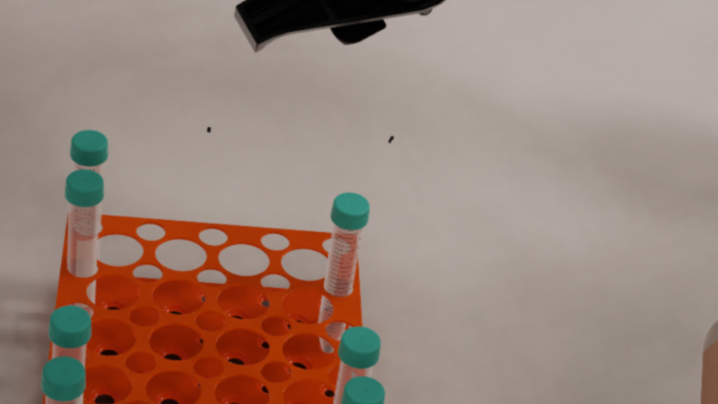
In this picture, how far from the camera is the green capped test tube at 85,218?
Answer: 0.979 m
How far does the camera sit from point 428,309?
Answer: 1.111 m
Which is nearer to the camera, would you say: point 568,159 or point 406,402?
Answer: point 406,402
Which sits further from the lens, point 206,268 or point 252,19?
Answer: point 206,268
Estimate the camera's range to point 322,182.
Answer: 1.195 m
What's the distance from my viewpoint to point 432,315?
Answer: 1.107 m
